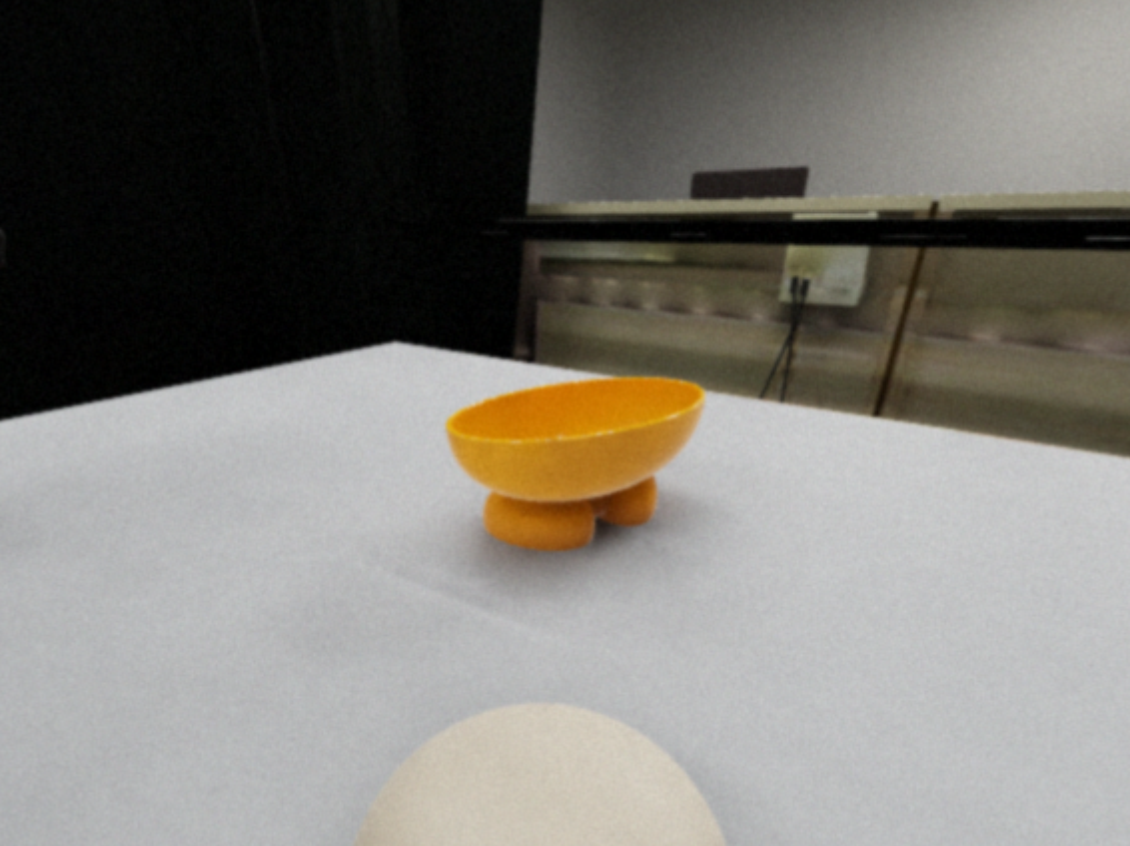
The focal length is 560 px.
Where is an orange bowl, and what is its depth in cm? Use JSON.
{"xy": [532, 455], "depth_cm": 20.6}
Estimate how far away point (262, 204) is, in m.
1.349
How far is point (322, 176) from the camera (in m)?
1.478
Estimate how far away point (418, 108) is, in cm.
134.6
